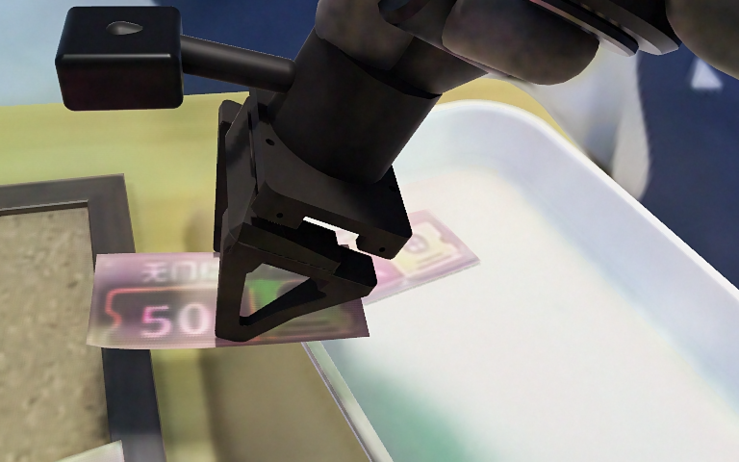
Input: distance from camera to pixel 13,229 (m)? A rough figure will do. Digits only.
Output: 0.50
Input: Tell me how far into the scene pixel 102,284 sits, measured from the camera. Report lengths in m. A rough figure will do. Digits only.
Output: 0.37
Input: Pixel 663,393 or pixel 354,131: which one is nearer the camera?
Output: pixel 354,131
